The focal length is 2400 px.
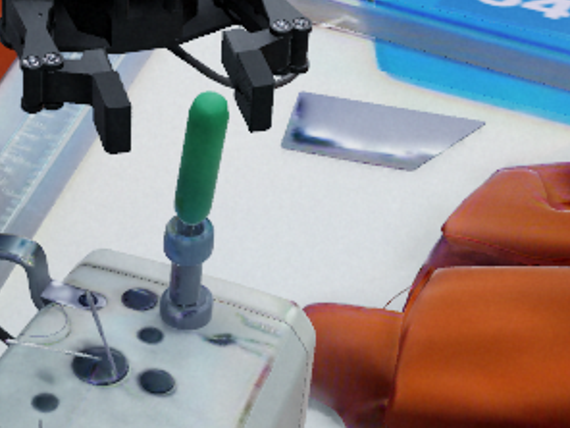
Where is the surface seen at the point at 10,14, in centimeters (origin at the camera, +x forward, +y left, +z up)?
(75.6, 8.7, 6.3)

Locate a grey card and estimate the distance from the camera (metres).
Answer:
(403, 132), 1.229 metres

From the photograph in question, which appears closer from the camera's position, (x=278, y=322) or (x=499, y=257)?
(x=278, y=322)

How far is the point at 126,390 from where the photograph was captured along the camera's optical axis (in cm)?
73.7

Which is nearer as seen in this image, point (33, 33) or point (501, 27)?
point (33, 33)

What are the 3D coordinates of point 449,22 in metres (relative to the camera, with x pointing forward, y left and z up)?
(1.315, -0.090, 0.105)

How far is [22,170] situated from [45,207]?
0.031m

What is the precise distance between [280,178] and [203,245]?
0.450m

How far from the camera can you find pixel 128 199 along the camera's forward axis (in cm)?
116.8

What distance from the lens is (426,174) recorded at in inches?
47.47

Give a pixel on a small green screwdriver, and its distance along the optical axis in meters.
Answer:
(199, 207), 0.724 meters

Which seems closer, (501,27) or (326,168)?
(326,168)

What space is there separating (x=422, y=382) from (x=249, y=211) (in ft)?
0.614

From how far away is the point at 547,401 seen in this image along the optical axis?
3.288 ft

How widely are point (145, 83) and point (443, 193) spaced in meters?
0.170

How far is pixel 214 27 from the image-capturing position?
2.556ft

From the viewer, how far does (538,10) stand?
4.371 ft

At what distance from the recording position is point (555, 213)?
1141 mm

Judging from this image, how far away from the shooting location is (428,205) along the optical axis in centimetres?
118.6
